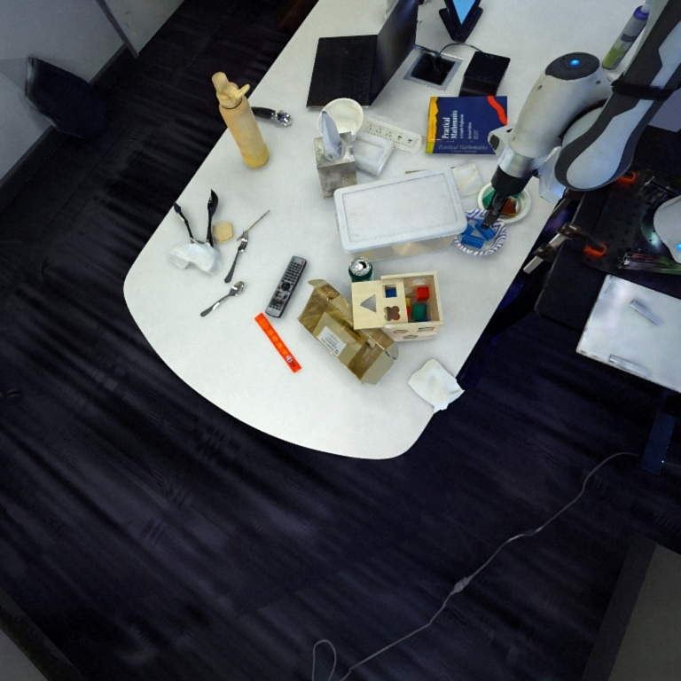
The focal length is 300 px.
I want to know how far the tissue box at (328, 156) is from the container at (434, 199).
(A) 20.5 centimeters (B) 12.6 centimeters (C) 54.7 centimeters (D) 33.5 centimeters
D
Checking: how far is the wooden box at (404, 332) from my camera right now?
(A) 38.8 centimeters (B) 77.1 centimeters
B
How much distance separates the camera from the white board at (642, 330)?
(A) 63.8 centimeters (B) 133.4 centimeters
A
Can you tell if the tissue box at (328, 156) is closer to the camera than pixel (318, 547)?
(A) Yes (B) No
A
